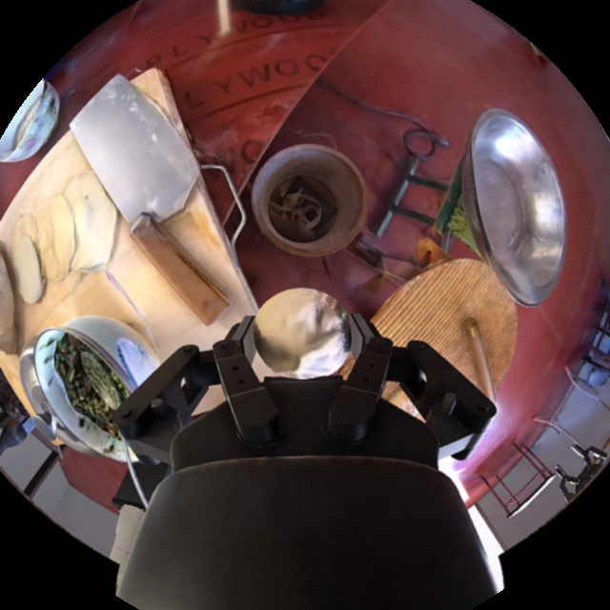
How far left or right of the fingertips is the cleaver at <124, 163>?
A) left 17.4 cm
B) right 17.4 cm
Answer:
A)
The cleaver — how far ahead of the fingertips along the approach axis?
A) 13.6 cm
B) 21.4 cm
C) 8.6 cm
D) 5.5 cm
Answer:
D)
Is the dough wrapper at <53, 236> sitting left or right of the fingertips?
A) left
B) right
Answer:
A)
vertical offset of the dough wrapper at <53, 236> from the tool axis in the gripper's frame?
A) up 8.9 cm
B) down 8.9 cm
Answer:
A)
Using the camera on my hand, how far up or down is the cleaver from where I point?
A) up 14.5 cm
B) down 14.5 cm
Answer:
A)
